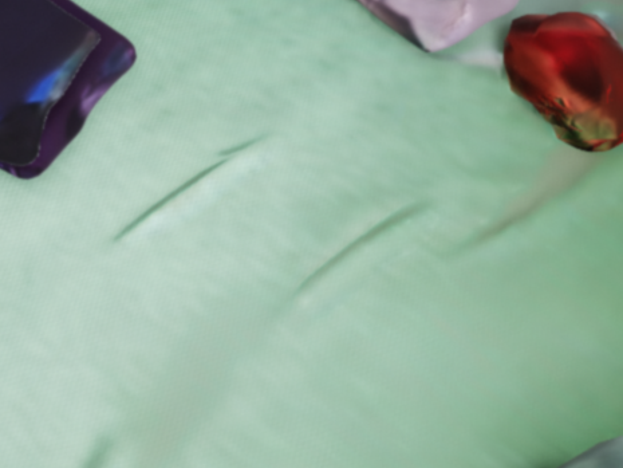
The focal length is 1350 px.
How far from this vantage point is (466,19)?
1.645 m

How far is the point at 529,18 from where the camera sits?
1660 millimetres

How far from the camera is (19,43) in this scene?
149.1cm

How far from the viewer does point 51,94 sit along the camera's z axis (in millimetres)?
1470

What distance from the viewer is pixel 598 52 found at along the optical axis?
1.607 metres
